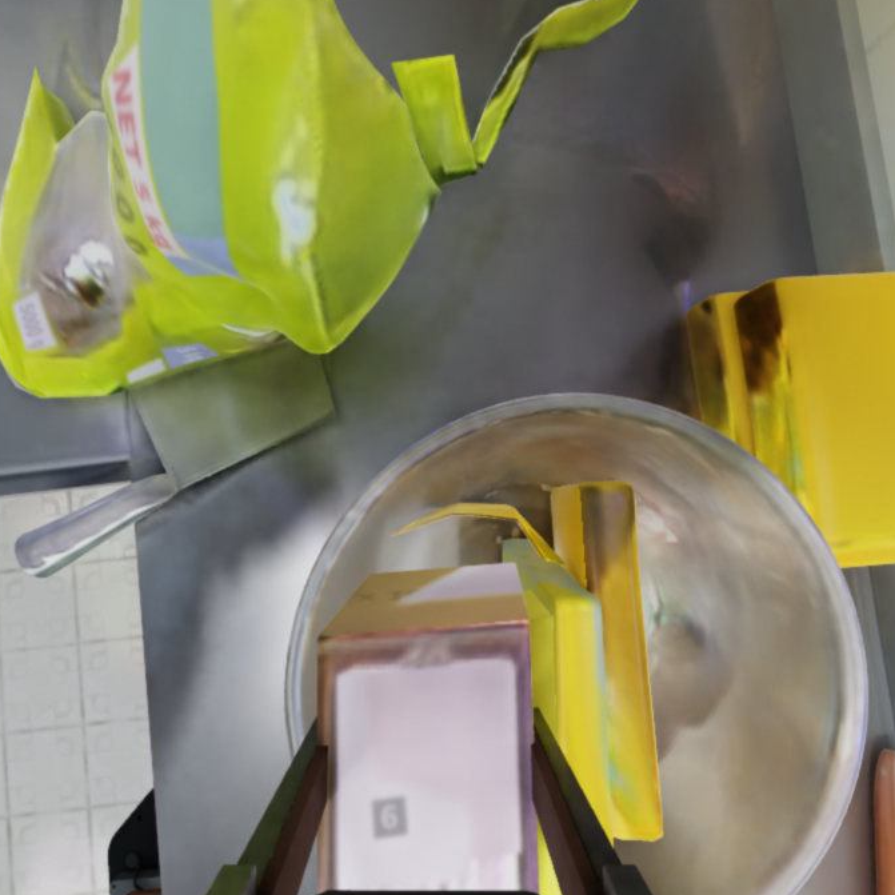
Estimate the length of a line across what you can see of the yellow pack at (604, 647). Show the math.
True size ≈ 18.4 cm
Opposite edges: (591, 481), (621, 840)
Size in pixels = sqrt((621 - 591)^2 + (840 - 481)^2) = 360 px
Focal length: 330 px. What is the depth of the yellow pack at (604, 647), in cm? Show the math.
Depth = focal length * true size / size in pixels = 330 * 18.4 / 360 = 16.9 cm
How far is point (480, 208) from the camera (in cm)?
28.1
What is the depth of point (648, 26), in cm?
28.8
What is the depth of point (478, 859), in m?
0.091
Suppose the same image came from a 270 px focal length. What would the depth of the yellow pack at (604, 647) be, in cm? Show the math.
Depth = focal length * true size / size in pixels = 270 * 18.4 / 360 = 13.8 cm
